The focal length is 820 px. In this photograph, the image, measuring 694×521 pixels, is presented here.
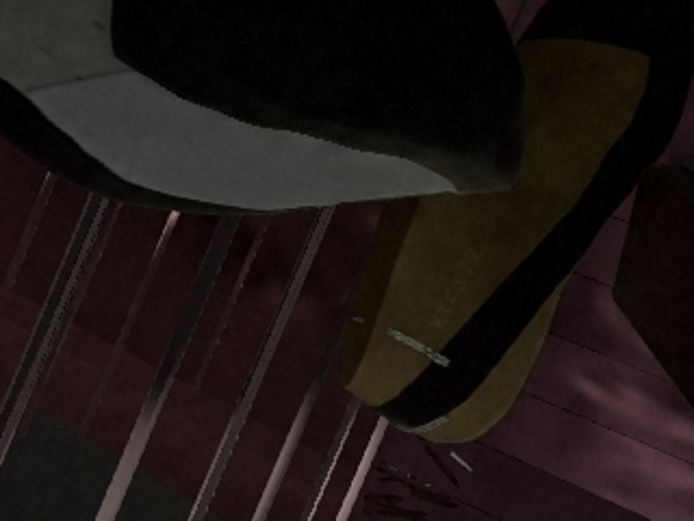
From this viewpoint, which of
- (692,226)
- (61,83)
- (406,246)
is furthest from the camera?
(406,246)

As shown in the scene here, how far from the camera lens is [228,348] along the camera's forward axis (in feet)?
2.348

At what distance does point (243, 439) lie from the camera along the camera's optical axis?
0.596 m

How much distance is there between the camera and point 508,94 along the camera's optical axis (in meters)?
0.146

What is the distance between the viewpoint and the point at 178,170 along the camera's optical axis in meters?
0.163

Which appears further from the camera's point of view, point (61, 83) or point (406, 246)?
point (406, 246)

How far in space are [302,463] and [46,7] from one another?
20.99 inches

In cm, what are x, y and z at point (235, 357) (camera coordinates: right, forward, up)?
(-9.9, 71.2, -8.5)

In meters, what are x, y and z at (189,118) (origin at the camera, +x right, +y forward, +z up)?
(-0.026, 0.136, 0.024)

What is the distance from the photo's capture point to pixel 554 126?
375 millimetres

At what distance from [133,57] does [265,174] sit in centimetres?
5.7

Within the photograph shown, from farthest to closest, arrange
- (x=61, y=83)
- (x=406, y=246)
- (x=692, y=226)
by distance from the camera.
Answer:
(x=406, y=246) → (x=61, y=83) → (x=692, y=226)

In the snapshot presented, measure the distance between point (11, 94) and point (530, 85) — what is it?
11.93 inches

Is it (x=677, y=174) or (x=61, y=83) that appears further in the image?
(x=61, y=83)

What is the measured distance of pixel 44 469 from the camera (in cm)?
46.6

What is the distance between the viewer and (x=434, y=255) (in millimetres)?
353

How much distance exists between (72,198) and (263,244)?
224 mm

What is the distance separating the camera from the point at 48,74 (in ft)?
0.397

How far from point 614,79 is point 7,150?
2.209 ft

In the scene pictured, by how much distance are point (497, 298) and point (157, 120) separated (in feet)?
0.820

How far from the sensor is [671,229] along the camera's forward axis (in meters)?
0.078

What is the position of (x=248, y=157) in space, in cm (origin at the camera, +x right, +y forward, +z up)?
(-1.9, 15.5, 1.9)
